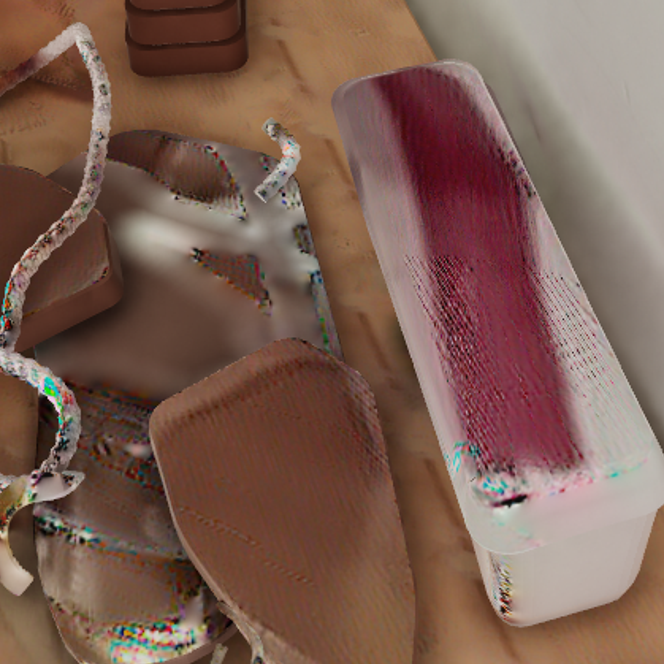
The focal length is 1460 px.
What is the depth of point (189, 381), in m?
0.466
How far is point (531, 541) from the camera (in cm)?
36.9
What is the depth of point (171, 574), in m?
0.417
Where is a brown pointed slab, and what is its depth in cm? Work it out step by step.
Location: (279, 471)
Endpoints: (201, 574), (402, 517)
Span in pixels = √((402 - 201)² + (574 - 517)²) = 209 px
Actual span ≈ 5.9 cm
Distance = focal length · actual span / span in pixels = 1460 · 5.9 / 209 = 41.2 cm
